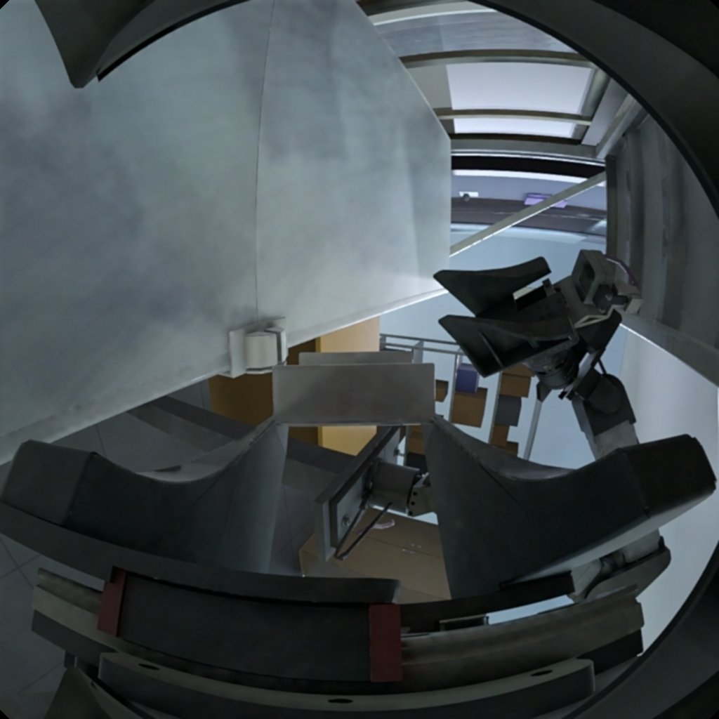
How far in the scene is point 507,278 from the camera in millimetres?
320

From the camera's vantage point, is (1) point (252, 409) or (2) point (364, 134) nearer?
(2) point (364, 134)

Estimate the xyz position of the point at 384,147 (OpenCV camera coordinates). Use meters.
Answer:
(0.032, -0.268, 0.382)

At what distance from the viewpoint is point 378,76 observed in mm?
335

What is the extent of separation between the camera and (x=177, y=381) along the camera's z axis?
17.5cm

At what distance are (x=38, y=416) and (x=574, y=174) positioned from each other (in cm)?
140.7

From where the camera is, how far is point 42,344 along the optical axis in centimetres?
10.1

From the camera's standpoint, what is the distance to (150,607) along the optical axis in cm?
2.4

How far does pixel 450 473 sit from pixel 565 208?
1.877 metres

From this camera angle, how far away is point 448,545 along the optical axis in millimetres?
107

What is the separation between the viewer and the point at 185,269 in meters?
0.168

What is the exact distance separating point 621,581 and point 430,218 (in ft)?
2.178

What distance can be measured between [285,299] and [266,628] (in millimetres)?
247

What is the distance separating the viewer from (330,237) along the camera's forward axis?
30.2 centimetres

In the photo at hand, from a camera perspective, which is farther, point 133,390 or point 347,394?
point 133,390

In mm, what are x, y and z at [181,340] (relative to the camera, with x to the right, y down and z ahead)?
(-98, -10, 174)

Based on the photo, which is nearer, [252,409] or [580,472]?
[580,472]

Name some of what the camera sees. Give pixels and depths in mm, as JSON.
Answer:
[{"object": "light grey clip", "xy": [335, 397], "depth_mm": 126}]
